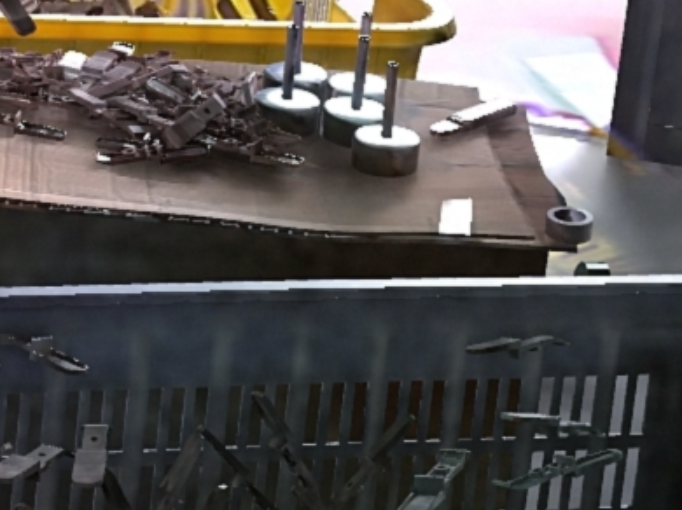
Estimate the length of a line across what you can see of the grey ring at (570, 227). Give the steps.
Physical size ≈ 3.9 cm
Edges: (546, 225), (592, 225)
Apparent size = 592 − 546 = 46 px
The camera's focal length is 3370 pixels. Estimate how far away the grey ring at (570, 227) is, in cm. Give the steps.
Depth = focal length × physical size / apparent size = 3370 × 3.9 / 46 = 285.7 cm
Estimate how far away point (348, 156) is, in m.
2.992
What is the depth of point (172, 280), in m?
2.832
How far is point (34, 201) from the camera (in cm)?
279.6
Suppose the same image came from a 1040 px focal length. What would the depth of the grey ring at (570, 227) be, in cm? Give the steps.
Depth = focal length × physical size / apparent size = 1040 × 3.9 / 46 = 88.2 cm
